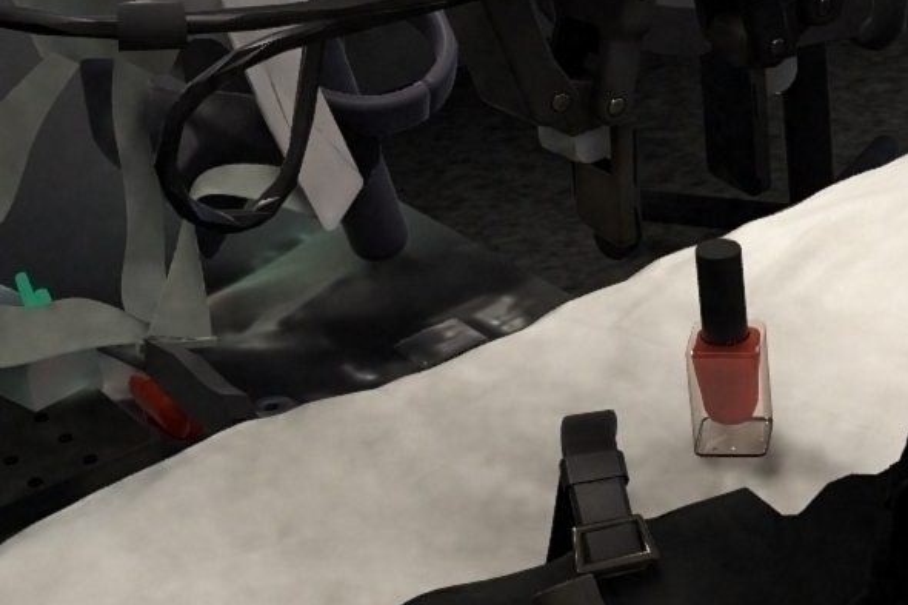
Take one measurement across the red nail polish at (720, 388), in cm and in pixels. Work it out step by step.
Actual span ~ 3.0 cm
Edges: (689, 391), (769, 385)
Apparent span = sqrt((769 - 689)**2 + (391 - 385)**2) = 80 px
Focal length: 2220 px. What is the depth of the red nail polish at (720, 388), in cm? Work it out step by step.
Depth = focal length * actual span / apparent span = 2220 * 3.0 / 80 = 83.2 cm
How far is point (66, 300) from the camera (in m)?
1.003
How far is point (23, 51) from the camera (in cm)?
154.6
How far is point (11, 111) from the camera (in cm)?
98.4
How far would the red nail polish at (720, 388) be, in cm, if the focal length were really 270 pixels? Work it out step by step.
Depth = focal length * actual span / apparent span = 270 * 3.0 / 80 = 10.1 cm
